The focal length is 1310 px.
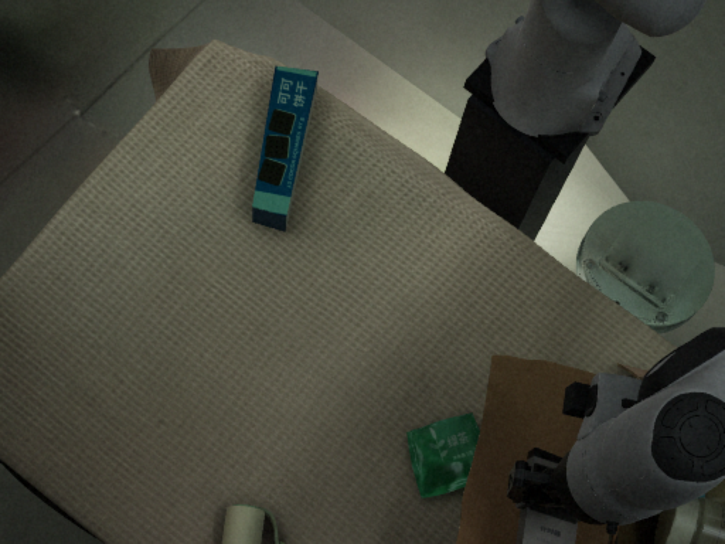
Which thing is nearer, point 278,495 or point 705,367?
point 705,367

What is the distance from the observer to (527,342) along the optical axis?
1.635 m

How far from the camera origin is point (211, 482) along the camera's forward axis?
5.056 ft

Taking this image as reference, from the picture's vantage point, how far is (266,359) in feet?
5.251

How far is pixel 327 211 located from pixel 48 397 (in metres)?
0.415

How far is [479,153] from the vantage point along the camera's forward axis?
1847 mm

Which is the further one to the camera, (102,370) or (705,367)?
(102,370)

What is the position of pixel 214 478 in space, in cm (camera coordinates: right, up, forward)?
(-17.4, -24.2, 154.3)

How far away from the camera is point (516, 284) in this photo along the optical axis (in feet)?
5.453

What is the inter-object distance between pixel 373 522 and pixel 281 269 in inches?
13.13

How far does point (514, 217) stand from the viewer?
75.53 inches

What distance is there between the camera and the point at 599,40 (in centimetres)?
153.9

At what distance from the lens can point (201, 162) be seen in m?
1.689

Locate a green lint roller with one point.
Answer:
(251, 523)

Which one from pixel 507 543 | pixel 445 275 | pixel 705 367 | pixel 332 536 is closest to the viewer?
pixel 705 367

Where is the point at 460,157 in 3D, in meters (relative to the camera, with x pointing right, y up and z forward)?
(0.142, 0.164, 1.895)

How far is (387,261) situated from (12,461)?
514mm

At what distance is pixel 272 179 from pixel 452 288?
0.864ft
